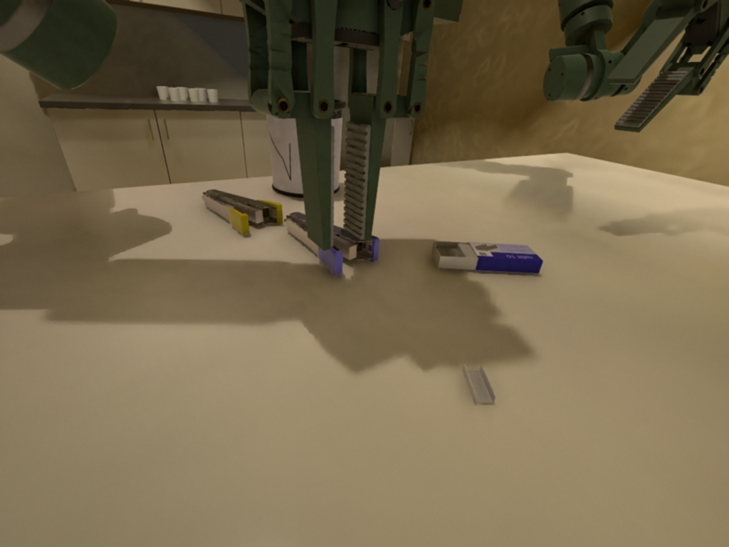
Of pixel <417, 283> and the grey staple strip at <476, 389>, the one sitting further away is pixel <417, 283>.
The distance from the camera to the yellow-tipped stapler at <270, 214> is thirty-two centimetres.
Pixel <117, 451> has a depth from the camera of twelve centimetres.
